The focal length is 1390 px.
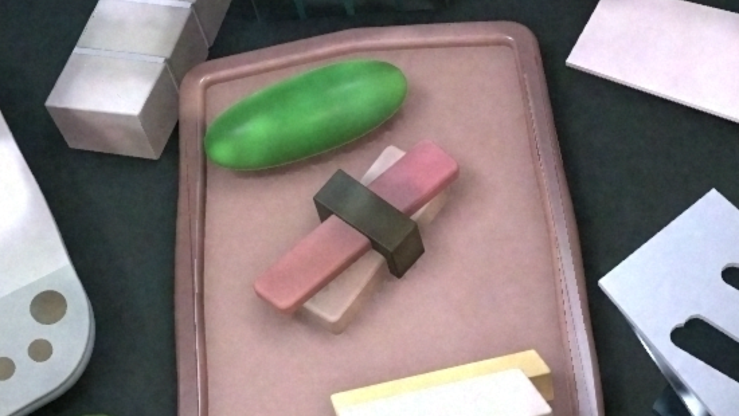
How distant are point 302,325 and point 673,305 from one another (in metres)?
0.20

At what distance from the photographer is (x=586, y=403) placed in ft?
1.59

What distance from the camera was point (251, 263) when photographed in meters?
0.54

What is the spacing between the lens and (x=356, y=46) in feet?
1.94

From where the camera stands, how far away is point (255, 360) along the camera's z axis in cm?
51.7

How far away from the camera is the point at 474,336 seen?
0.51 m

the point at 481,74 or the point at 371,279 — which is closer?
the point at 371,279

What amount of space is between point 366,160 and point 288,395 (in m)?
0.11

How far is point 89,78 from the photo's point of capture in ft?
1.89

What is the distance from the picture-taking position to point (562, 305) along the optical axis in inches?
19.95

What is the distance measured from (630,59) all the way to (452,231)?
0.11 meters

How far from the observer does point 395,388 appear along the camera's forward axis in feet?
1.57

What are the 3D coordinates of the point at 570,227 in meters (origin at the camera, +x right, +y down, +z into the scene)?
(0.076, 0.007, 0.524)

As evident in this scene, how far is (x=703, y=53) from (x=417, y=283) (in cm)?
15.8

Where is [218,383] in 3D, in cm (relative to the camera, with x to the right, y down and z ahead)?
(-5.6, 6.5, 51.4)

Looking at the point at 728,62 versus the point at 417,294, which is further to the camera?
the point at 728,62

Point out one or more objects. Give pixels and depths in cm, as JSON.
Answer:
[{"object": "green cucumber", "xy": [352, 108], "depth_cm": 54.7}, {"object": "white flat utensil", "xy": [683, 62], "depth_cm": 56.8}, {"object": "white box", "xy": [128, 70], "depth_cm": 57.6}]
